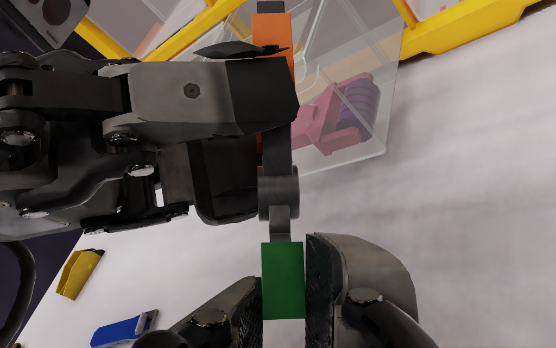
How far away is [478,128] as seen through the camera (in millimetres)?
230

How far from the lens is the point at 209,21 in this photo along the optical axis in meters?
0.328

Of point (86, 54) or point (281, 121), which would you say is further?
point (86, 54)

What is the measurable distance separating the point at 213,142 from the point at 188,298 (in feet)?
0.624

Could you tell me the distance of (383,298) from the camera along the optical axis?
97 mm

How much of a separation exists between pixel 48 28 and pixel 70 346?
0.336 m

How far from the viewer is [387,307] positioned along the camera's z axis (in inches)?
3.22

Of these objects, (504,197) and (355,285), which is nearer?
(355,285)

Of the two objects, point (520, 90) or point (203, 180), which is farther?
point (520, 90)

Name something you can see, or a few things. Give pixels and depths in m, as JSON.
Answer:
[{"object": "nippers", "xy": [286, 196], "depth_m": 0.134}, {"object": "yellow casing", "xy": [89, 259], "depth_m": 0.482}, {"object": "green block", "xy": [284, 302], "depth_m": 0.120}]

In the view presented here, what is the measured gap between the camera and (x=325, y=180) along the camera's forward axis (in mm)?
294

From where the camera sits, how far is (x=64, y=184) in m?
0.113

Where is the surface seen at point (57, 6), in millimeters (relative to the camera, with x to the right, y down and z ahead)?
(-105, -80, 194)

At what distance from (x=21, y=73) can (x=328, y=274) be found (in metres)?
0.093

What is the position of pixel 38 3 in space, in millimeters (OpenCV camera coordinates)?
(-108, -77, 183)

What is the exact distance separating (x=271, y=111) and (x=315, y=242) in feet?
0.136

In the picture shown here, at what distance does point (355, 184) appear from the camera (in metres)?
0.270

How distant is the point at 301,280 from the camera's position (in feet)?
0.400
